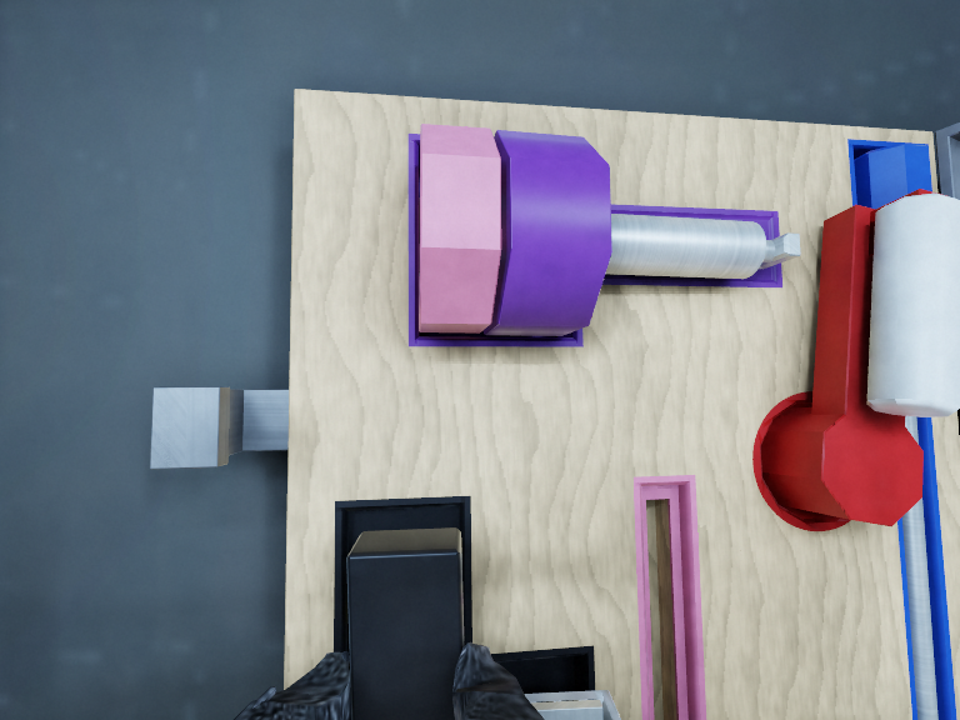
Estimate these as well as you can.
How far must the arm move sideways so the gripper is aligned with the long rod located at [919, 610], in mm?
right: 128 mm
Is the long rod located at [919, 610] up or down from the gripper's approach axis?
down
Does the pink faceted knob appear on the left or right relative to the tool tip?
right
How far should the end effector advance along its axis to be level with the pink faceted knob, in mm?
24 mm
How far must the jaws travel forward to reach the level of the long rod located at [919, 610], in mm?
32 mm
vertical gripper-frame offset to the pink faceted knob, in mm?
up: 89 mm
